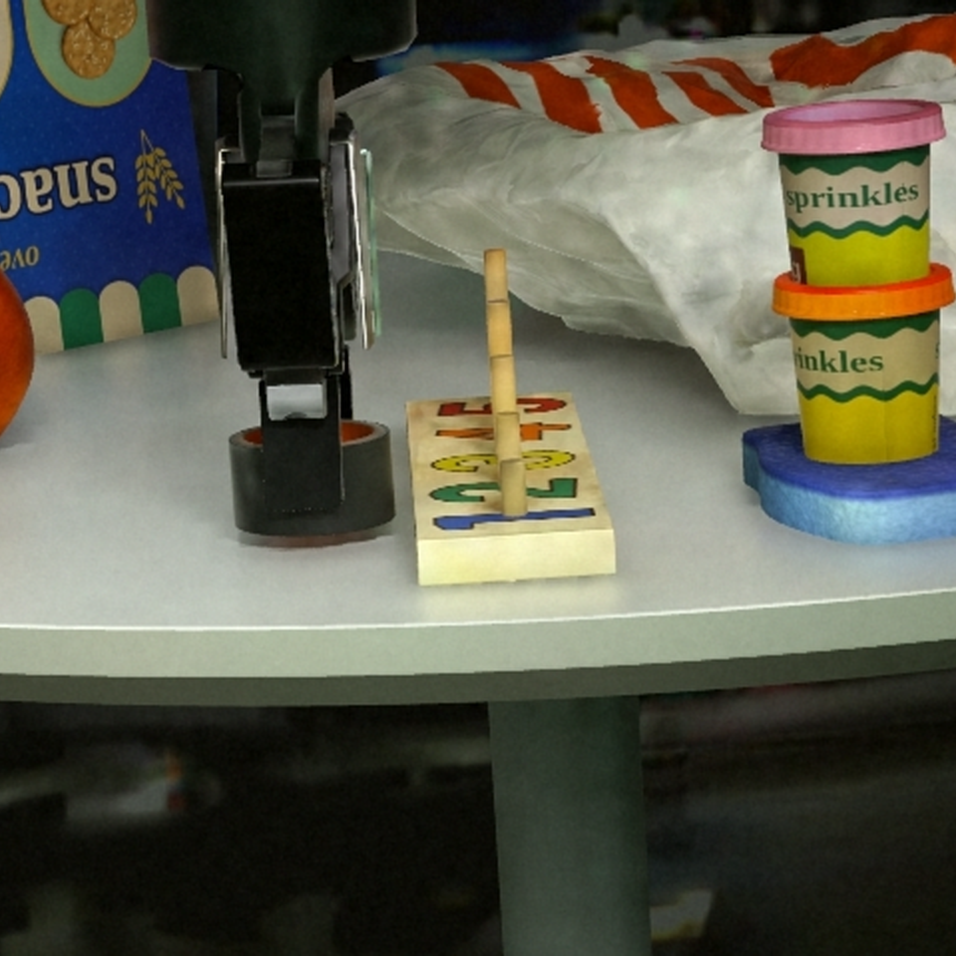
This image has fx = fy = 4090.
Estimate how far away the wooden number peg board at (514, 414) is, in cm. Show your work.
True size ≈ 5.3 cm
Endpoints: (406, 423), (575, 410)
Size in pixels = √((575 - 406)² + (423 - 410)²) = 169 px
Depth = focal length · true size / size in pixels = 4090 · 5.3 / 169 = 128.3 cm
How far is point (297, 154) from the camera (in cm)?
110.8
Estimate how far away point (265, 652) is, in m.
1.066
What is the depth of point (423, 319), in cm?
155.8
